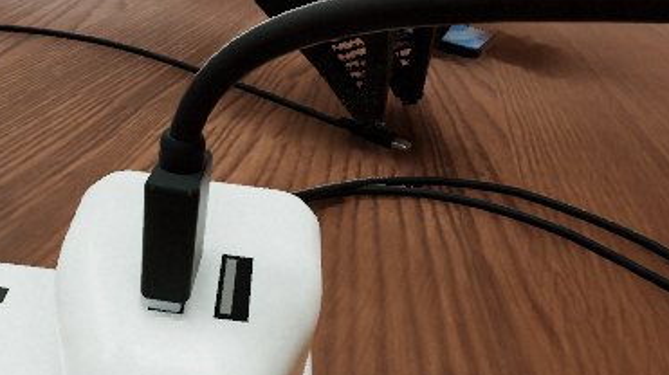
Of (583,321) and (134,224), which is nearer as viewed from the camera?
(134,224)

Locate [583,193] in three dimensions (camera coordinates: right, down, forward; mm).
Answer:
(115, 5, 296)

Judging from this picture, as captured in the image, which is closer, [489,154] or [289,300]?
[289,300]

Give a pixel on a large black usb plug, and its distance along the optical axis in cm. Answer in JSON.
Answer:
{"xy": [181, 186], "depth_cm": 7.0}

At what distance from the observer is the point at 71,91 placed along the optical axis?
0.29 metres

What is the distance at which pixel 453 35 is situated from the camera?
50.0 centimetres

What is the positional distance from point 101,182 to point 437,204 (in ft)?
0.59

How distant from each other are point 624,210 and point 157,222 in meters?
0.27

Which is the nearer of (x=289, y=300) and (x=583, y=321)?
(x=289, y=300)

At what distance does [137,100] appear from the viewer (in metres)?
0.29

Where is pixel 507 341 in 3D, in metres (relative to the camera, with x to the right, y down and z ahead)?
(0.053, 0.049, 0.186)

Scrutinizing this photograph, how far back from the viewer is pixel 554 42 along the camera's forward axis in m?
0.58

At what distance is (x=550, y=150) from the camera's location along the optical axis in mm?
338

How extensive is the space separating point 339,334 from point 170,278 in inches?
4.13

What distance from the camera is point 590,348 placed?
192mm

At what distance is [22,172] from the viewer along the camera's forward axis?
0.21 m

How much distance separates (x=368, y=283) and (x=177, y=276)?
0.13m

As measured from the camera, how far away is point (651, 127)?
0.41 metres
